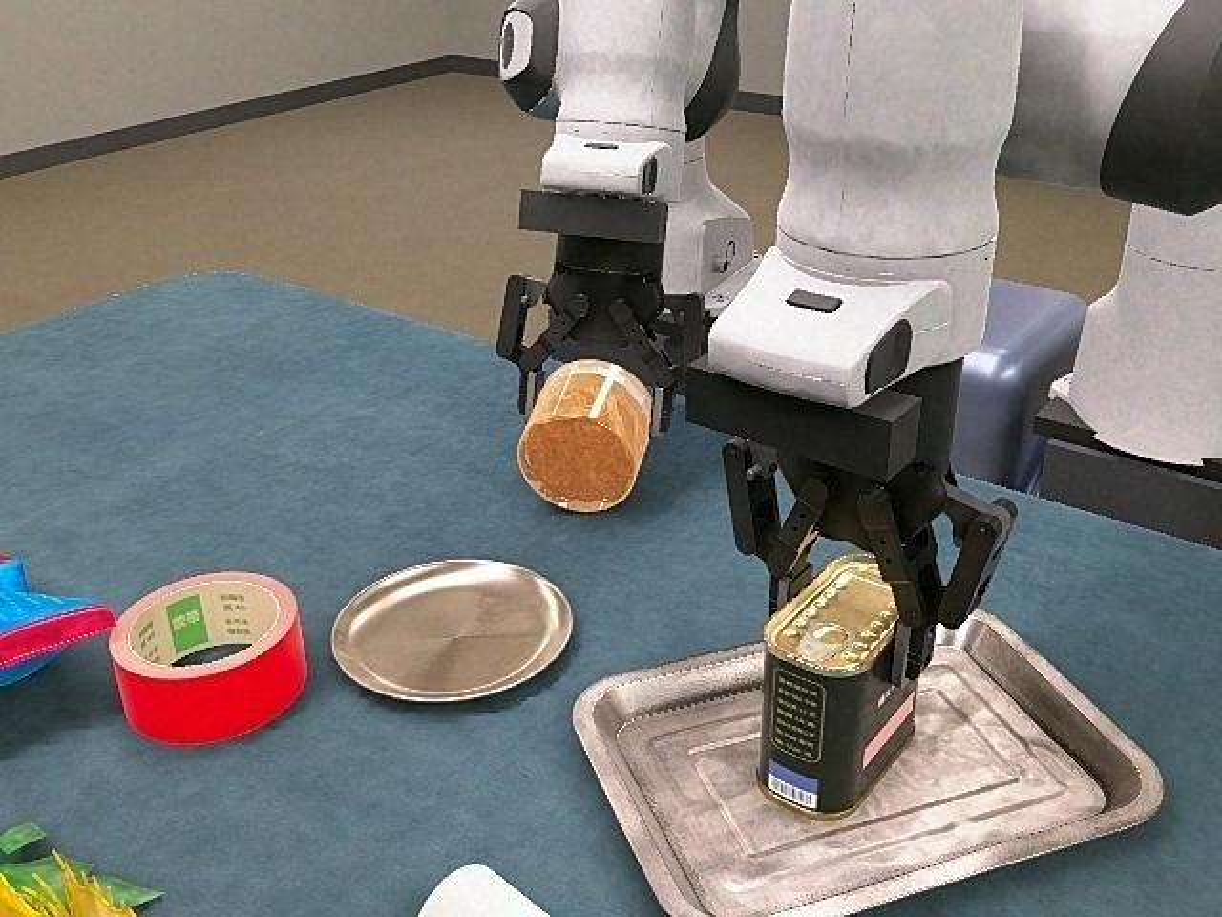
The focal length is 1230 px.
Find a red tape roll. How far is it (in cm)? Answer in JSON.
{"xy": [178, 633], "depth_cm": 71.5}
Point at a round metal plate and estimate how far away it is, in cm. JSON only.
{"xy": [474, 635], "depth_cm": 73.3}
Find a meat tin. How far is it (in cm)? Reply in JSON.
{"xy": [839, 700], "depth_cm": 55.8}
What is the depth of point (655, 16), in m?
0.781
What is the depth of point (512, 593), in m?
0.769
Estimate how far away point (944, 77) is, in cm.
43.4
